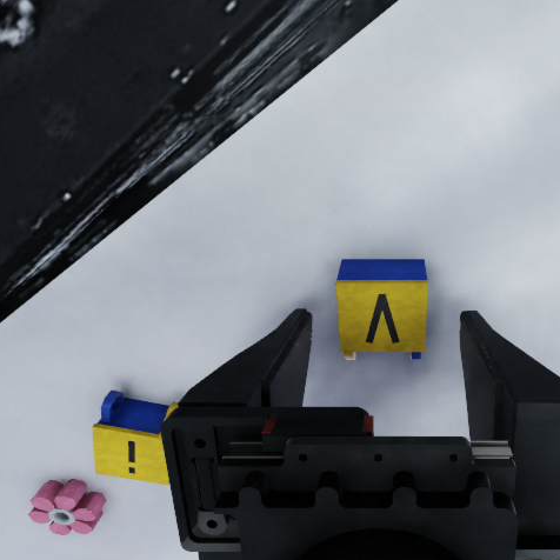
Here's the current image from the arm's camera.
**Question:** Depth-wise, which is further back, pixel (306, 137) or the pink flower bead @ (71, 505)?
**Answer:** Of pixel (306, 137) and the pink flower bead @ (71, 505), the one sitting further away is the pink flower bead @ (71, 505).

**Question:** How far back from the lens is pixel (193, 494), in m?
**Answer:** The depth of pixel (193, 494) is 0.144 metres.

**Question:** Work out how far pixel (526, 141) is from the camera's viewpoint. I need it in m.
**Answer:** The camera sees pixel (526, 141) at a depth of 0.167 metres.

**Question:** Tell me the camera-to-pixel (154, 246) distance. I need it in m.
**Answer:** The estimated depth of pixel (154, 246) from the camera is 0.242 metres.

